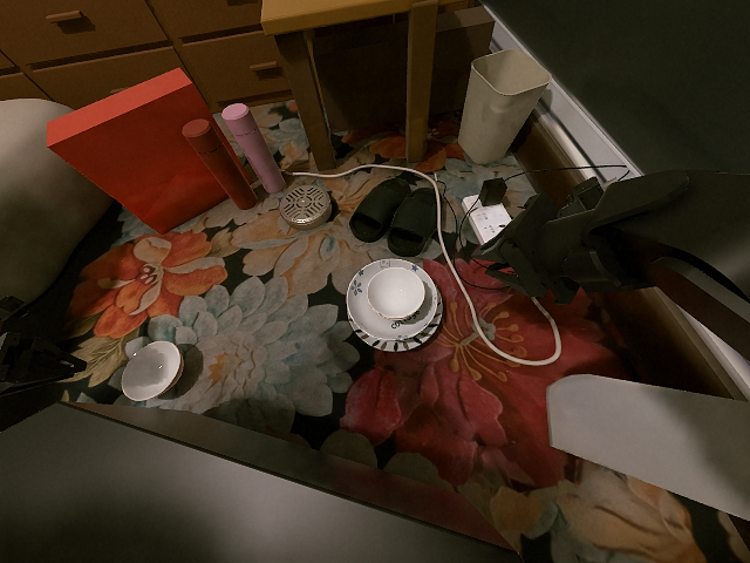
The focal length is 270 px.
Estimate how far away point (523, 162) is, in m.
0.76
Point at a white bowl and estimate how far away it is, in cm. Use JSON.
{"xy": [151, 380], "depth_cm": 54.6}
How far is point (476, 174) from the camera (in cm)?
76.3
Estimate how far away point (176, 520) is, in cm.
24.1
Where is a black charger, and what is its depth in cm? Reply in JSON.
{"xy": [493, 192], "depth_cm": 62.6}
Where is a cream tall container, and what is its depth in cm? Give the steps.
Location: (486, 114)
Edges: (467, 87), (523, 123)
Size in the image = √((523 − 467)² + (123 − 87)²) = 67 px
Actual size ≈ 16.9 cm
Depth = focal length × actual size / size in the image = 270 × 16.9 / 67 = 68.1 cm
